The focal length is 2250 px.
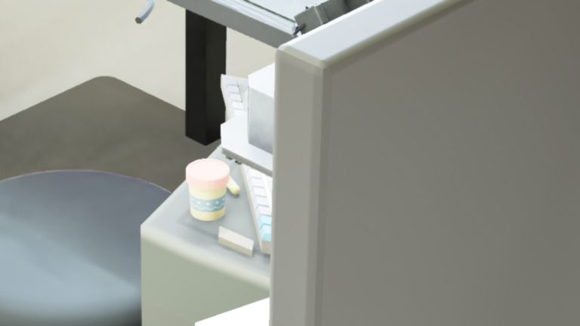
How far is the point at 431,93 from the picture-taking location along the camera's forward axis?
949 mm

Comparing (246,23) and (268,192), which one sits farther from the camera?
(246,23)

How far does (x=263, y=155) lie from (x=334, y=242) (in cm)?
127.0

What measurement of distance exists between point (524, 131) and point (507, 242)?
0.188ft

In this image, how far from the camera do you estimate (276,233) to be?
0.941 meters

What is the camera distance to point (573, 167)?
1.065 m

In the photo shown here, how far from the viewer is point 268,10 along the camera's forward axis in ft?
8.329

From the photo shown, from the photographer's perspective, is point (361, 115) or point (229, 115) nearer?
point (361, 115)

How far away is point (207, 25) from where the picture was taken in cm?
368.3

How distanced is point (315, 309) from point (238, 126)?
1.314m

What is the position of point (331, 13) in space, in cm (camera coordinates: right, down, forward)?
(4.0, -14.4, 216.9)

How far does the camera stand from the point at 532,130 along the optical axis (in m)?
1.023

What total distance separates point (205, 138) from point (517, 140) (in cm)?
278.4

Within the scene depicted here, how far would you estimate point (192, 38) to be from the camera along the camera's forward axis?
371.6 centimetres

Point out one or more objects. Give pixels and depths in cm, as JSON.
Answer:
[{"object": "small rectangular block", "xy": [231, 236], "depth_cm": 231.2}, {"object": "lidded container", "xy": [202, 179], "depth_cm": 232.3}]

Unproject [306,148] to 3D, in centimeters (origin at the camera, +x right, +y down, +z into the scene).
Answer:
(0.7, -0.6, 90.8)

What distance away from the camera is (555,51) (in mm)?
1014

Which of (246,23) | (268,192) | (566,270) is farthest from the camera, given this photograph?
(246,23)
